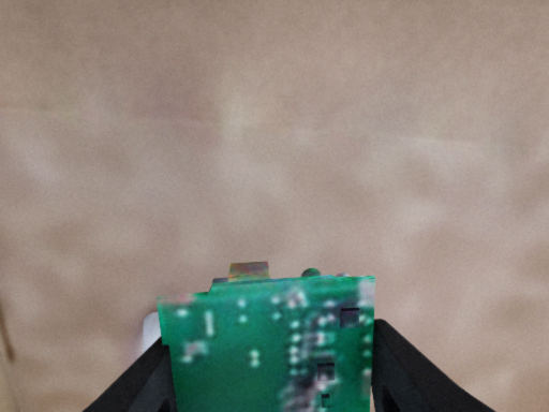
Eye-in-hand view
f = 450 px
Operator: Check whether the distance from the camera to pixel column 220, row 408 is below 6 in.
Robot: Yes.
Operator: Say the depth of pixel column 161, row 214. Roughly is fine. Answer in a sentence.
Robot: Seen from the camera, pixel column 161, row 214 lies at a depth of 6 in.
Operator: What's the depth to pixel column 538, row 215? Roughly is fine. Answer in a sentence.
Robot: The distance from the camera to pixel column 538, row 215 comes out to 5 in.
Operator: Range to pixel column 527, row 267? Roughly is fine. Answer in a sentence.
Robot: In camera coordinates, pixel column 527, row 267 has a depth of 6 in.
